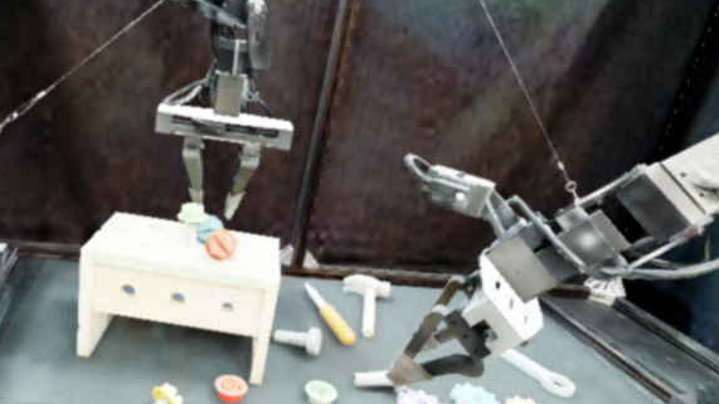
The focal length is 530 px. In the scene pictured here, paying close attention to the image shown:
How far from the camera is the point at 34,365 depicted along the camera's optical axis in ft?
1.612

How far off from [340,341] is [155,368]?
251mm

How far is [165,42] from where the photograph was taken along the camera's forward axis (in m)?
0.706

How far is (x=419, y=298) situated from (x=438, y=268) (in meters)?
0.102

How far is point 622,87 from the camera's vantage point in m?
0.990

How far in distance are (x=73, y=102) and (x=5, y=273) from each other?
0.827 ft

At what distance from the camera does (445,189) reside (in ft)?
1.360

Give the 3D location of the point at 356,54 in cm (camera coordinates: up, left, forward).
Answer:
(21.5, 1.2, 81.0)

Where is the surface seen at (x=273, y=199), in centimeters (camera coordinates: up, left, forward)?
(0.3, 14.0, 83.4)

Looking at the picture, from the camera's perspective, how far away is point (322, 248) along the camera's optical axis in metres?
0.891

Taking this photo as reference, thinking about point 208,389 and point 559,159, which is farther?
point 559,159

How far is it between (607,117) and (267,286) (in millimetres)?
712

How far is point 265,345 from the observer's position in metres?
0.553

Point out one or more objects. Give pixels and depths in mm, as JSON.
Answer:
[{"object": "wooden box", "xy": [139, 254], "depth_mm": 513}, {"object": "grey wrench", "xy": [529, 368], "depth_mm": 748}, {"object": "hammer", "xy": [355, 283], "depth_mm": 857}]

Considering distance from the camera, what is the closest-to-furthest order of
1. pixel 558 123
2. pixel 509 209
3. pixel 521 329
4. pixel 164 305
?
1. pixel 521 329
2. pixel 509 209
3. pixel 164 305
4. pixel 558 123

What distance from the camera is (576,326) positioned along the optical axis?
92.4 cm

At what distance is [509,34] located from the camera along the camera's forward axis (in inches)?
34.93

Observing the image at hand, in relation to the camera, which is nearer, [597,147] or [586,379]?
[586,379]
